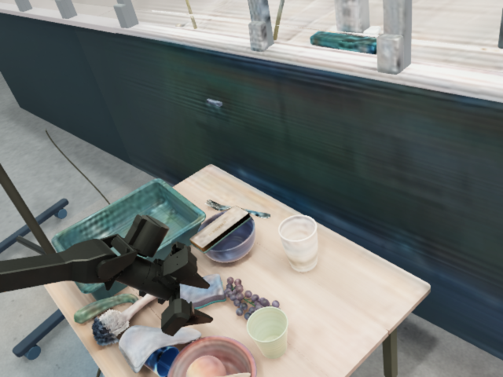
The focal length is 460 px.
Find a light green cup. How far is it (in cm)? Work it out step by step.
Pixel: (273, 321)
Opposite edges: (267, 307), (267, 357)
Apparent size = 357 - 307 = 50 px
Real size: about 9.5 cm
Depth = focal length * real size / apparent size = 460 * 9.5 / 50 = 87.4 cm
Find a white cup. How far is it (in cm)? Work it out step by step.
Pixel: (304, 243)
Opposite edges: (297, 215), (297, 270)
Apparent size = 270 - 215 = 55 px
Real size: about 12.7 cm
Depth = focal length * real size / apparent size = 460 * 12.7 / 55 = 106.2 cm
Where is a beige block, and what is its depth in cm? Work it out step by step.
Pixel: (209, 232)
Opposite edges: (195, 247), (245, 210)
Apparent size = sqrt((245 - 195)^2 + (247 - 210)^2) = 62 px
Real size: about 15.2 cm
Depth = focal length * real size / apparent size = 460 * 15.2 / 62 = 112.8 cm
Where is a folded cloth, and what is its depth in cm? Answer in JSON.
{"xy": [144, 339], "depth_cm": 91.3}
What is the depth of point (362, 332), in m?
0.904
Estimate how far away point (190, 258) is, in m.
0.865
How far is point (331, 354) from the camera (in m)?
0.880
